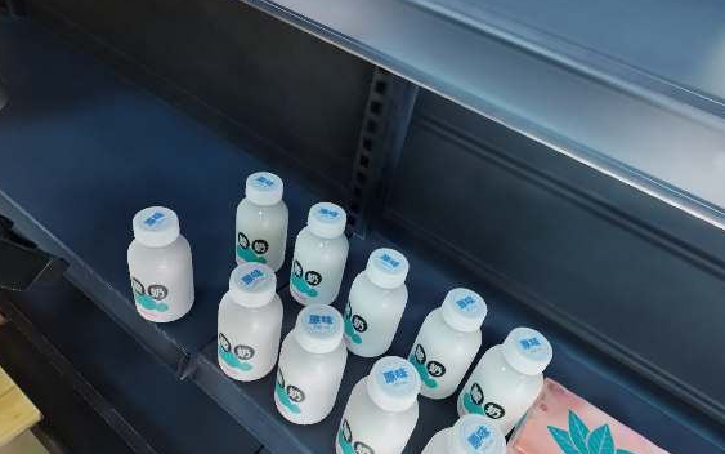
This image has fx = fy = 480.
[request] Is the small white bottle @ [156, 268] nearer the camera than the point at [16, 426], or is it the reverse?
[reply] The small white bottle @ [156, 268]
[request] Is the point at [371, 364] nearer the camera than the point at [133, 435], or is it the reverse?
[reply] The point at [371, 364]
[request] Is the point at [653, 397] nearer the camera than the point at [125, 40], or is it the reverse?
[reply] The point at [653, 397]
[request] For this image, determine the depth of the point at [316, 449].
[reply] 444 millimeters
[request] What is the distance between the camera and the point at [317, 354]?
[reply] 401 millimeters
